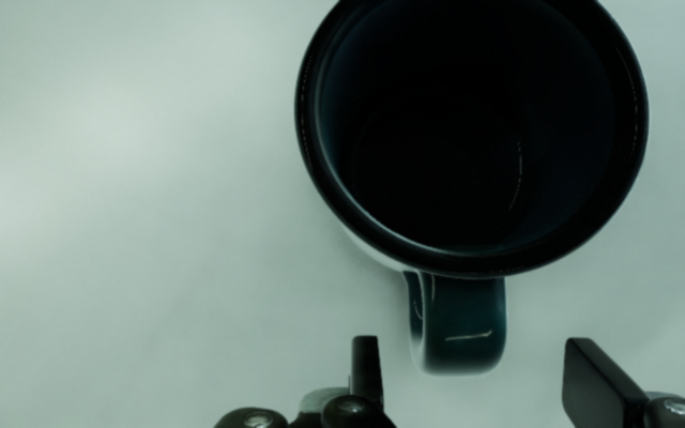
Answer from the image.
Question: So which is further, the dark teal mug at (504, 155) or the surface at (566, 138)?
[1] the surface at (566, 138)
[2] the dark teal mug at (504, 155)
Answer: [2]

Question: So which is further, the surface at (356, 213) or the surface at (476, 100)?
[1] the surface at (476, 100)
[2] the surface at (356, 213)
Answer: [1]

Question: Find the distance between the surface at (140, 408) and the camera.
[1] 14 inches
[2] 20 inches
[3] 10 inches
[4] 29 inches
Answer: [3]

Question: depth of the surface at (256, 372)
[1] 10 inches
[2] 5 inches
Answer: [1]

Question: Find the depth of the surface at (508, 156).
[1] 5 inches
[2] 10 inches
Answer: [2]

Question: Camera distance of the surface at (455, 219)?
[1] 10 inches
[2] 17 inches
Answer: [1]

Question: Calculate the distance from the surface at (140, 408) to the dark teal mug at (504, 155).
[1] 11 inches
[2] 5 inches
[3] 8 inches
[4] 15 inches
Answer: [3]

